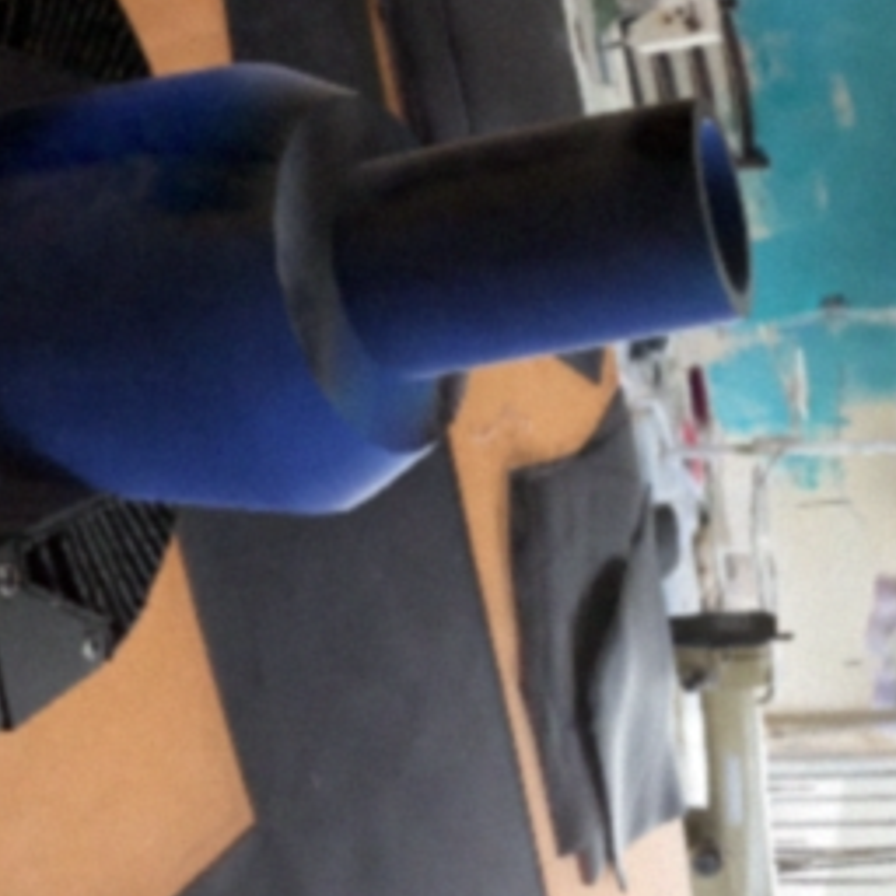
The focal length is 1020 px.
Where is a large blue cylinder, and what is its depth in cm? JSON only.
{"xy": [197, 257], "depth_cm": 11.7}
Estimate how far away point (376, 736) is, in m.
0.490
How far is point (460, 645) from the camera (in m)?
0.583
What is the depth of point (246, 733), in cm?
40.1
